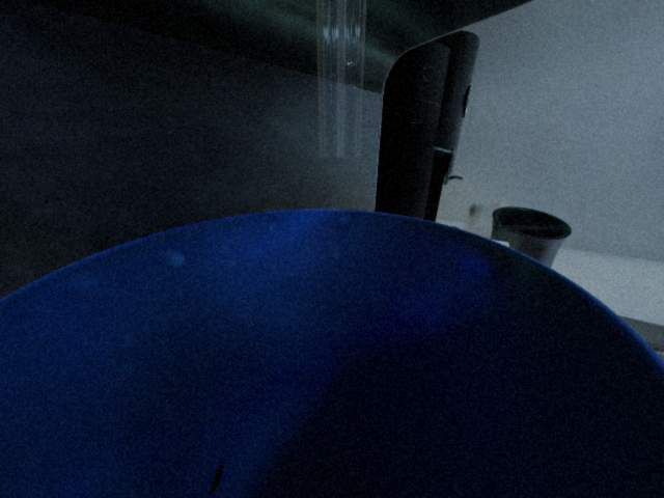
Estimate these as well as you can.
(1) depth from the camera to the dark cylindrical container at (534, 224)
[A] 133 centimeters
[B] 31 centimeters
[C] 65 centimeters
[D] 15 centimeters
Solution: C
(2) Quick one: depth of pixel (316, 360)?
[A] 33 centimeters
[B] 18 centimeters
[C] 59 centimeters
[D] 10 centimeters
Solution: D
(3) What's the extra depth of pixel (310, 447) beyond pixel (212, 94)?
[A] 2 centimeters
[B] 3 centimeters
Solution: B
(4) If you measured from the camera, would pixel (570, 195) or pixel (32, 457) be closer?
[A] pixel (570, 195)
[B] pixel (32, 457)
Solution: B
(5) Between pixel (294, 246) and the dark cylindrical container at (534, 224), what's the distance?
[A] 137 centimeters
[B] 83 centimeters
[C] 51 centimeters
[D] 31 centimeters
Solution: B
